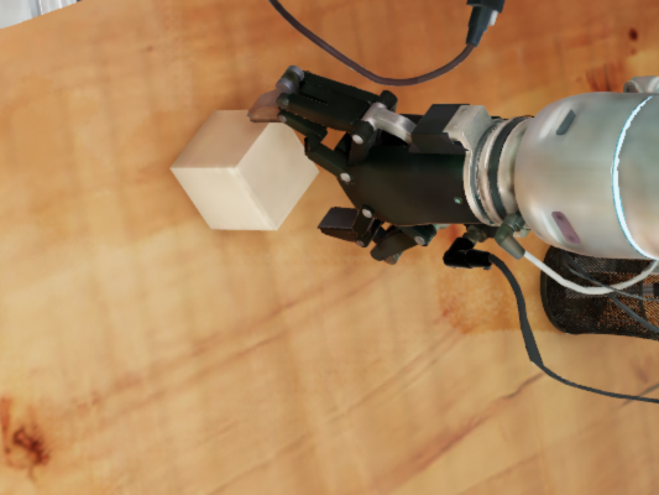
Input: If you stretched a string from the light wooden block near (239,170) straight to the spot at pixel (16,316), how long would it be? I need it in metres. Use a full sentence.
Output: The light wooden block near (239,170) and the spot at pixel (16,316) sit about 0.18 meters from each other.
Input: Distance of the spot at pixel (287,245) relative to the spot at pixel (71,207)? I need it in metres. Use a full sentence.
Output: Measured in 3D, the distance from the spot at pixel (71,207) to the spot at pixel (287,245) is 0.21 meters.
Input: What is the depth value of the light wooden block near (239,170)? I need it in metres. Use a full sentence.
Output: Relative to the camera, the light wooden block near (239,170) sits at a depth of 1.88 meters.
